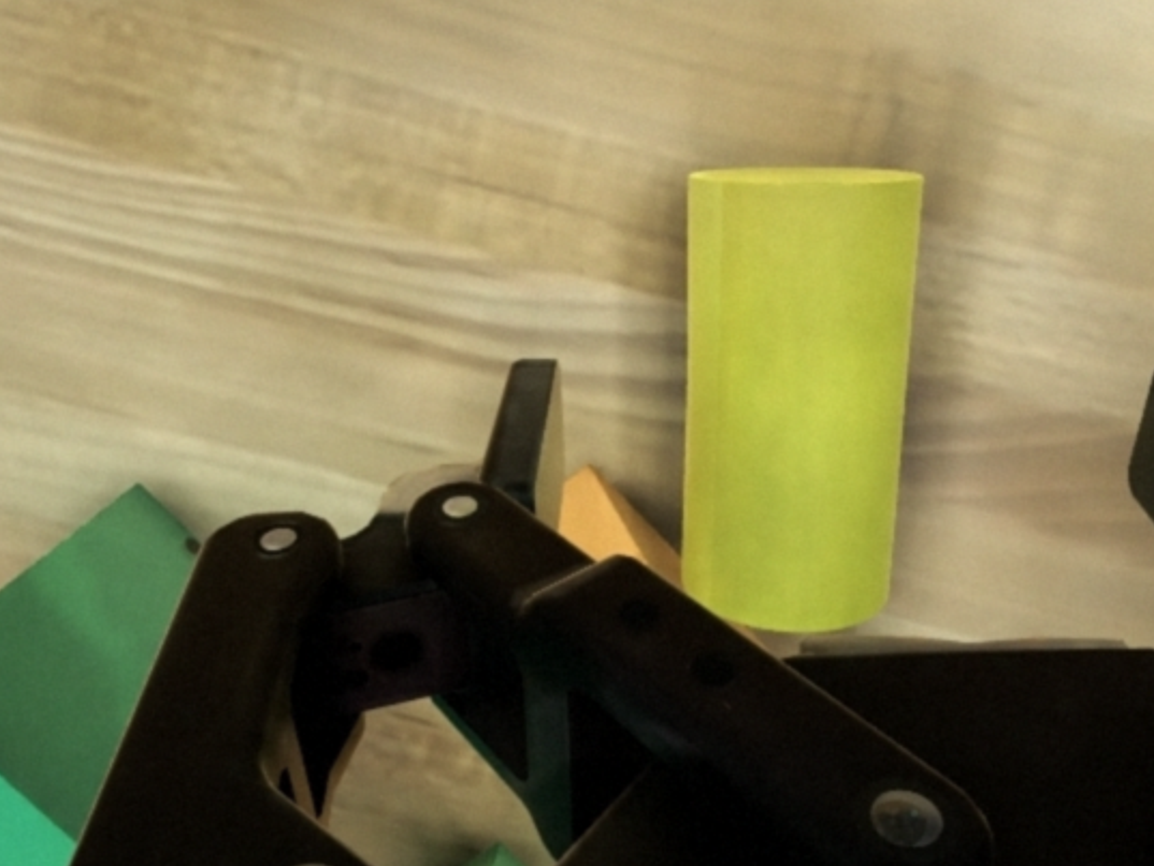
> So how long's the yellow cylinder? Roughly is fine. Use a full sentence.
End to end, the yellow cylinder spans about 3 in.
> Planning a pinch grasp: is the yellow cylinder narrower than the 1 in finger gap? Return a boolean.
false
